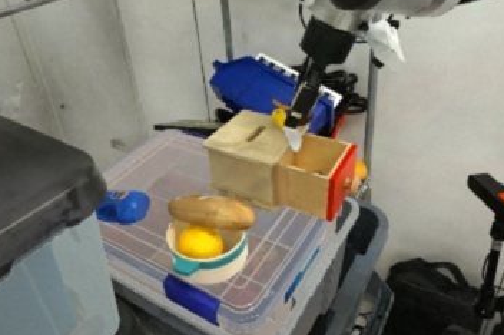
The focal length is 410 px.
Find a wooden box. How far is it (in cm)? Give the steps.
Location: (239, 158)
Endpoints: (203, 148), (359, 184)
Apparent size = √((359 - 203)² + (184 - 148)²) = 160 px
Real size ≈ 27.6 cm
Distance = focal length · real size / apparent size = 410 · 27.6 / 160 = 70.7 cm
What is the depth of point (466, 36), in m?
1.073
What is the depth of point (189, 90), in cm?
174.9
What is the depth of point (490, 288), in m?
0.745
